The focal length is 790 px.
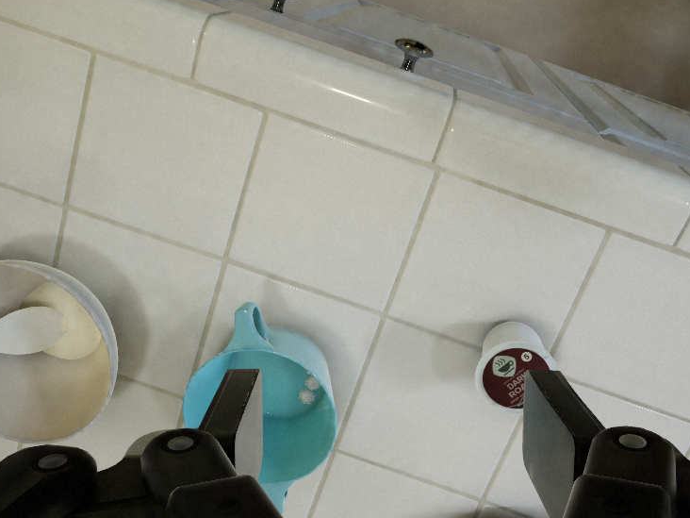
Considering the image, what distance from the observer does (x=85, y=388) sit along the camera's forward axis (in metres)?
0.538

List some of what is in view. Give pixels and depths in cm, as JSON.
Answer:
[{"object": "white plastic spoon", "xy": [22, 336], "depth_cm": 53.9}]

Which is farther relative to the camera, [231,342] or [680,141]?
[680,141]

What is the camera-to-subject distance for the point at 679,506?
4.62 inches

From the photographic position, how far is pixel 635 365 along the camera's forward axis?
509 millimetres

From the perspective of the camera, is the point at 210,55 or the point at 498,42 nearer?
the point at 210,55

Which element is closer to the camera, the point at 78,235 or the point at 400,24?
the point at 78,235

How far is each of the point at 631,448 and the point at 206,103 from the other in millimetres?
407

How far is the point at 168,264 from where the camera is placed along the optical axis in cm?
52.7

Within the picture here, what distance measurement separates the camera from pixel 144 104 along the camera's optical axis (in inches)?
19.35

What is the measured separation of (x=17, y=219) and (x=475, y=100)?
1.028ft

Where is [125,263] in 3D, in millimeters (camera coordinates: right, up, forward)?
(-148, -3, 531)

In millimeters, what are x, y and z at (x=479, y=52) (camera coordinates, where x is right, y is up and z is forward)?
(170, 261, 991)

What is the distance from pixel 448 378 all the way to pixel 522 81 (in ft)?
1.377

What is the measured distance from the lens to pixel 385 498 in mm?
569

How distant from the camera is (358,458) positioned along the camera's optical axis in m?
0.560

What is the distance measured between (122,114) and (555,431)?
1.358 feet

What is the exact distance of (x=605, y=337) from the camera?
505 millimetres
